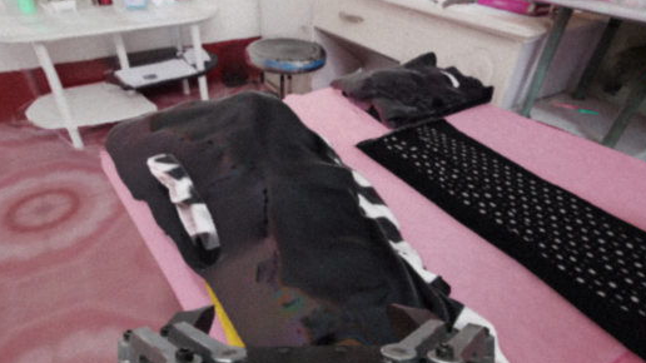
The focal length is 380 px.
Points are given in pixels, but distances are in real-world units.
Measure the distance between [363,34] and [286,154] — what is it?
104.5 centimetres

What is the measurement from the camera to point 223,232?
0.410 m

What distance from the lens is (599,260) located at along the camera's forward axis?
1.670 ft

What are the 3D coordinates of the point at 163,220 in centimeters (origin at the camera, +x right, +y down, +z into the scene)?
(-21.0, 5.2, 48.7)

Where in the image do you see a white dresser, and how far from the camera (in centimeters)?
(389,33), 126.8 centimeters

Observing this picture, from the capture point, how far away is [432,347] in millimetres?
135

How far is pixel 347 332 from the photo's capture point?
286 mm

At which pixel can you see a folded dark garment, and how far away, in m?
(420, 79), 0.868 m

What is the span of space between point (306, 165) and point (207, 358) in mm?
329

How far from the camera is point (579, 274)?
0.487m

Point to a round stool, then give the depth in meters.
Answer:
(278, 61), 1.432 meters

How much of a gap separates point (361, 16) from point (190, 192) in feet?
3.595

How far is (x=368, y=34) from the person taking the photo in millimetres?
1349

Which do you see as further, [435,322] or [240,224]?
[240,224]

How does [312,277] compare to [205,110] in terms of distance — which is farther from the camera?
[205,110]

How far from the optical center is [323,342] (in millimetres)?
288

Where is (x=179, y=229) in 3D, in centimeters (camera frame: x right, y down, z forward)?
(-18.1, 6.0, 46.7)

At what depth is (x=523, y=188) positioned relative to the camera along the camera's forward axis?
63.0 centimetres

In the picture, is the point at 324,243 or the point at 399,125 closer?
the point at 324,243

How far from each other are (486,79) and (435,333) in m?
1.032
